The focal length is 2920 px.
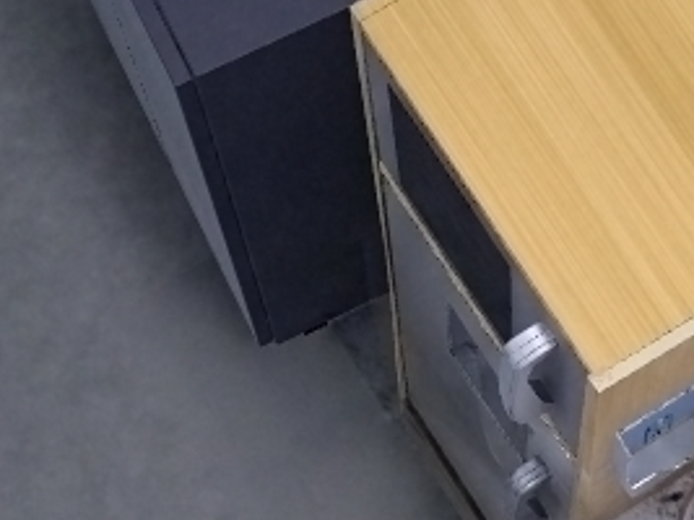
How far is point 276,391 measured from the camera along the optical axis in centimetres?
286.2

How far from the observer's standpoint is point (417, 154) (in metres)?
1.908

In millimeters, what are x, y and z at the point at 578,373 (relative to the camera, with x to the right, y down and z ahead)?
(143, 70, 1802)

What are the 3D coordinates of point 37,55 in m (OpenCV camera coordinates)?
(-0.313, -0.207, 2.978)

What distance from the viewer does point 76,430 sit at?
286.2 cm

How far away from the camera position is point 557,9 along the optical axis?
1.822m

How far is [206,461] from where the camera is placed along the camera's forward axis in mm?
2846

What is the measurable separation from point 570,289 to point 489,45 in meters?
0.166

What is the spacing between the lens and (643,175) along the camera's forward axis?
1787 millimetres

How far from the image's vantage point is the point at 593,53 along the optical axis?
5.946 ft

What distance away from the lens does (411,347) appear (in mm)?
2502

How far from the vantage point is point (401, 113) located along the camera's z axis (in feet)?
6.142

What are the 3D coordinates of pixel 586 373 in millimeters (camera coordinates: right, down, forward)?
(146, 69, 1775)
